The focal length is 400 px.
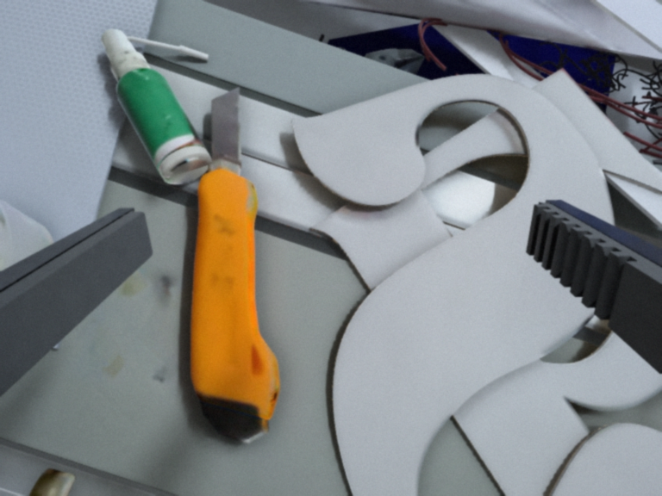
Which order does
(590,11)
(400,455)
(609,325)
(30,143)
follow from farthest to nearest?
(590,11) → (30,143) → (400,455) → (609,325)

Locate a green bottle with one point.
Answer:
(173, 130)

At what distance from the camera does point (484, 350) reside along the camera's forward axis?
230mm

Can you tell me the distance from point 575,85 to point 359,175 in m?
0.152

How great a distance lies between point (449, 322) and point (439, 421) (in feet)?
0.179

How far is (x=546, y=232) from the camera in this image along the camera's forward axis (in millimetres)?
89

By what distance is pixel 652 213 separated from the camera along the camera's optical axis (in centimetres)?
23.6

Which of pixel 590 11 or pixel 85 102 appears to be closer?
pixel 85 102

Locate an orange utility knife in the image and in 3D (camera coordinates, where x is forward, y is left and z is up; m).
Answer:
(230,343), at (0.214, 0.053, -0.050)

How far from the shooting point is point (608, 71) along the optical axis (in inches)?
14.42

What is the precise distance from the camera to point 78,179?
0.240 m

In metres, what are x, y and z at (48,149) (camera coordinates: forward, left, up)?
(0.242, 0.169, 0.059)

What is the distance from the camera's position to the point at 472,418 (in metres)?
0.231

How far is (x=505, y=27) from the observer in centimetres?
33.6

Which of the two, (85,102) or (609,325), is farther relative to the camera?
(85,102)

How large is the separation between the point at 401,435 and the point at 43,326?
0.201m

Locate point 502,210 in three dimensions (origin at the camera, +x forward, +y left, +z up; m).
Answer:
(0.243, -0.103, 0.023)

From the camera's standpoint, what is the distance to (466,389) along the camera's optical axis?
0.227m

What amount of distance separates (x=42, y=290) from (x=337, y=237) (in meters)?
0.189
